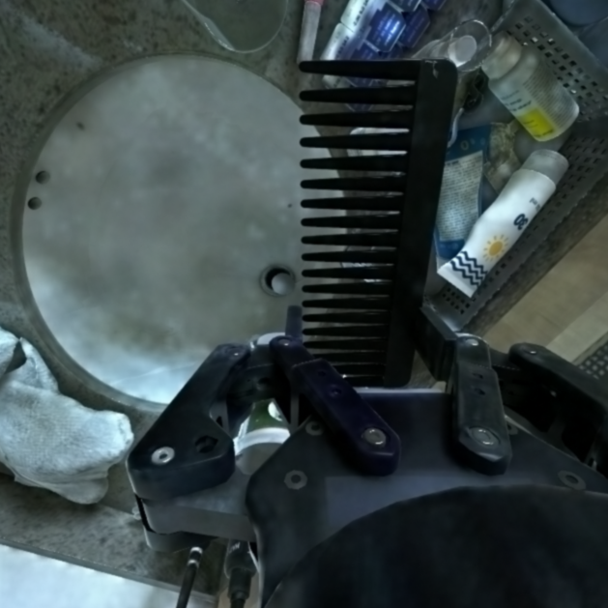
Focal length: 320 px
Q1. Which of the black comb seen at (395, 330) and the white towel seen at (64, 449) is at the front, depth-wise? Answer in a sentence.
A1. Checking the black comb seen at (395, 330) against the white towel seen at (64, 449), the one with less depth is the black comb.

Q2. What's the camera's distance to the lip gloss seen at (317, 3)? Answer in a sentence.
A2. The lip gloss seen at (317, 3) appears at a camera distance of 9.9 in.

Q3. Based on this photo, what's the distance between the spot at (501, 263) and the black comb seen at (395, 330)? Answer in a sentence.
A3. Between the spot at (501, 263) and the black comb seen at (395, 330), the distance is 8.5 in.

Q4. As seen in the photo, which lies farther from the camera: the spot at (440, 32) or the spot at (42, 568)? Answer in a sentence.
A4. Looking at the spot at (440, 32) and the spot at (42, 568), the one further back is the spot at (42, 568).

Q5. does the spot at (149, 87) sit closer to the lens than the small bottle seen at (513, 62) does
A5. no

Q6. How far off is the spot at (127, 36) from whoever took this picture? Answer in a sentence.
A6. The distance between the lens and the spot at (127, 36) is 10.5 in.

